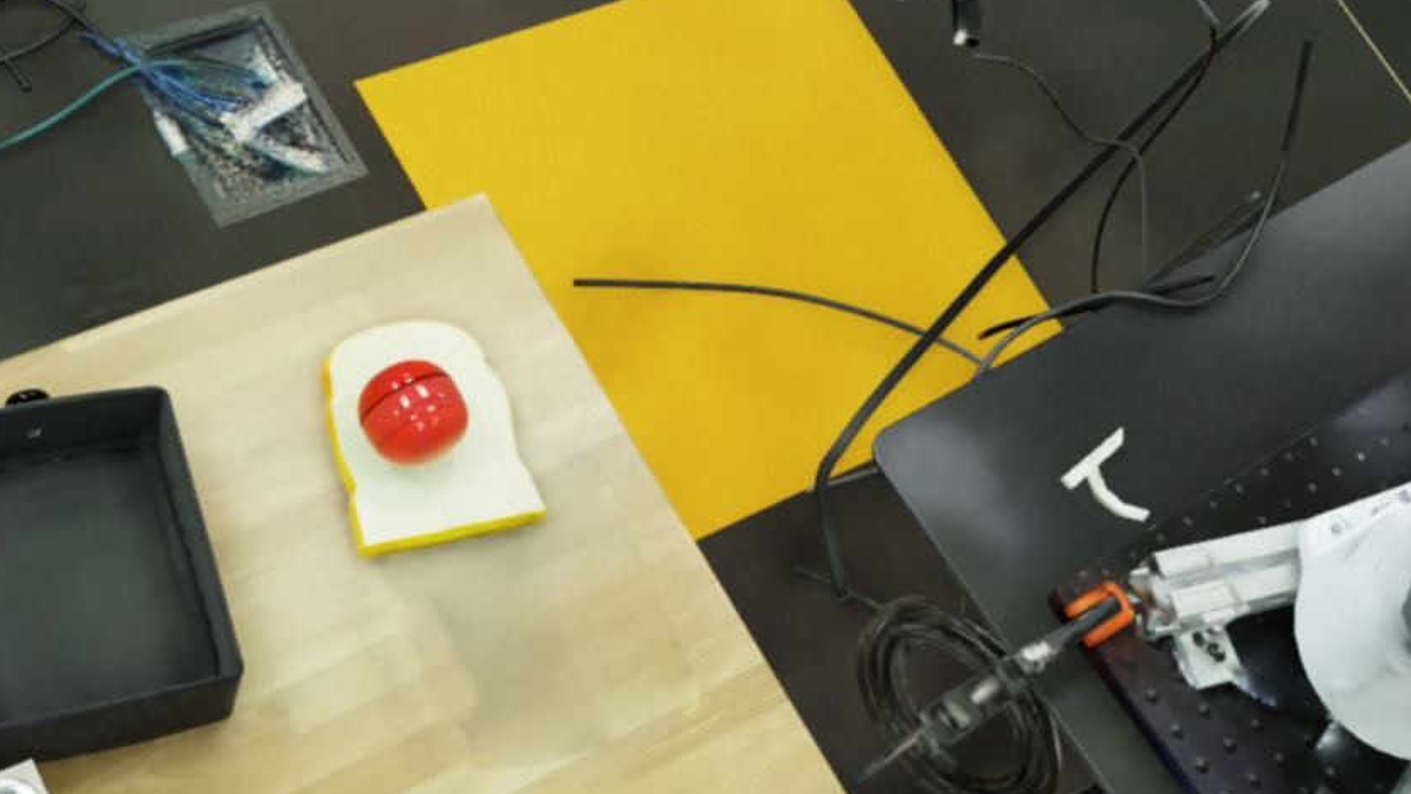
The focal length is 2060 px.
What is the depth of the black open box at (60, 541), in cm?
107.7
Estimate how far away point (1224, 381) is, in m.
1.387
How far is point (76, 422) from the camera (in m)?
1.080
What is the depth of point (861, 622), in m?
2.053
